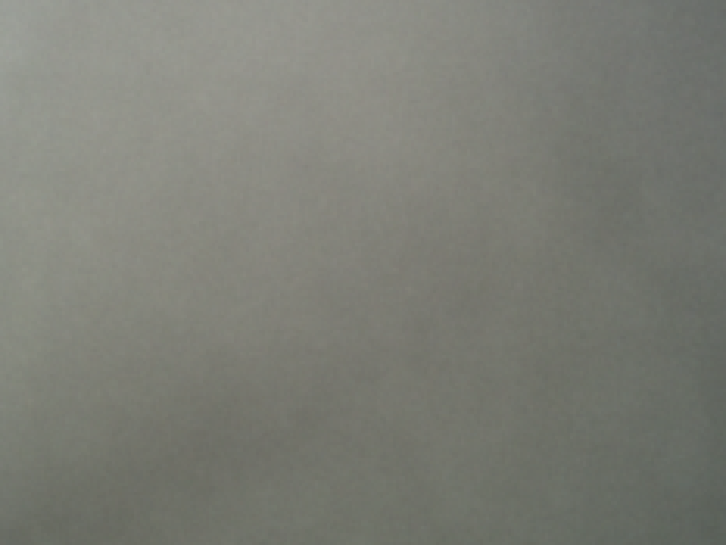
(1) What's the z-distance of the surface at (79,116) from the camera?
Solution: 2.6 inches.
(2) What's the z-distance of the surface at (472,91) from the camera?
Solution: 2.7 inches.
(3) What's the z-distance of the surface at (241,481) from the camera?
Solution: 2.9 inches.
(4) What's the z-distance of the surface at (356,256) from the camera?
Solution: 2.8 inches.
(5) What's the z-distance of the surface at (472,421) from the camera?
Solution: 2.9 inches.
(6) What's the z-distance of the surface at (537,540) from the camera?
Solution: 3.0 inches.
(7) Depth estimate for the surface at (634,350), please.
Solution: 2.9 inches.
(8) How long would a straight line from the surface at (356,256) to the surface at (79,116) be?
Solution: 0.6 inches.
